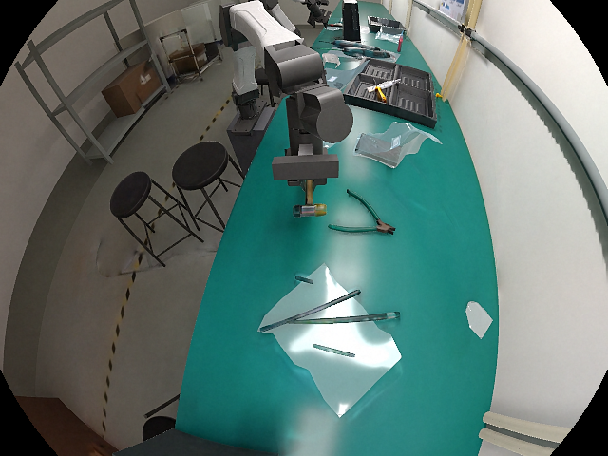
(1) how far is it the hammer located at (315, 209) to the small bag located at (474, 318)
Use centimetres. Round it. Answer in a sentence.
Solution: As the crow flies, the hammer located at (315, 209) to the small bag located at (474, 318) is 43 centimeters.
(2) Is the tweezers located at (367, 318) less than 20 centimeters away from where the picture was taken? (yes/no)
Solution: No.
(3) Could you check if the clear bag located at (371, 359) is closer to the camera than 22 centimeters? (yes/no)
Solution: No.
(4) Between the small bag located at (474, 318) and the stool located at (135, 191), what's closest to the camera? Answer in a sentence.
Solution: Of the small bag located at (474, 318) and the stool located at (135, 191), the one in front from the camera's view is the small bag.
(5) Which has more distance from the camera: the hammer located at (315, 209) or the point at (153, 306)? Answer in a sentence.
Solution: Ranking the point at (153, 306) and the hammer located at (315, 209) by depth, the farther comes out as the point at (153, 306).
(6) How far off is the point at (335, 63) from whoever took this picture (centimetres)? Round it. Answer in a sentence.
Solution: In camera coordinates, the point at (335, 63) has a depth of 95 centimeters.
(7) Depth of the point at (537, 200) from the viewer (centimetres)? Round it. Answer in a sentence.
Solution: The image puts the point at (537, 200) at a depth of 32 centimeters.
(8) From where this photo was taken, how far away is the point at (102, 330) (centimetres)? Round it. Answer in a sentence.
Solution: Measured from the camera, the point at (102, 330) is 121 centimeters away.
